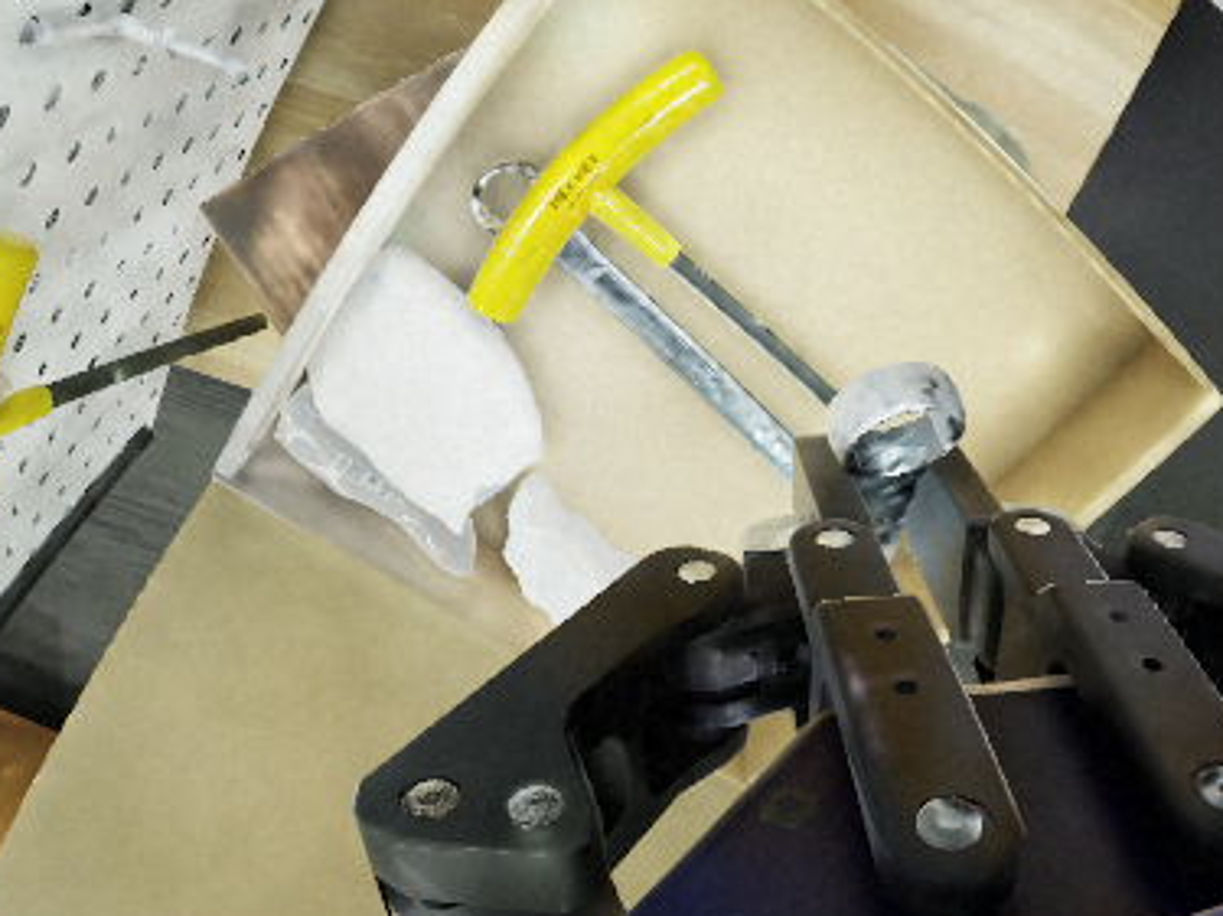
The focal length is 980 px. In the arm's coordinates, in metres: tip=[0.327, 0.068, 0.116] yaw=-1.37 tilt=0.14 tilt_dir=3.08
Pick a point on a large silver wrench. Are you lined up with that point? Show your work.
Large silver wrench: at (621, 288)
Where the gripper would land: (787, 217)
Gap right in the picture ~ -0.055 m
Gap up in the picture ~ -0.020 m
Picture right, in the arm's axes = (cos(yaw), sin(yaw)) = (cos(-1.37), sin(-1.37)) = (0.199, -0.980)
Picture up, in the arm's axes = (-sin(yaw), cos(yaw)) = (0.980, 0.199)
Move = gap right * picture right + gap up * picture up = -0.055 * (0.199, -0.980) + (-0.020) * (0.980, 0.199) = (-0.031, 0.050) m
Target = tip + move = (0.327, 0.068) + (-0.031, 0.050) = (0.296, 0.118) m
Length of the move = sqrt((-0.031)**2 + 0.050**2) = 0.059 m
Lined up (within 0.02 m)? 0.059 >= 0.02, so no
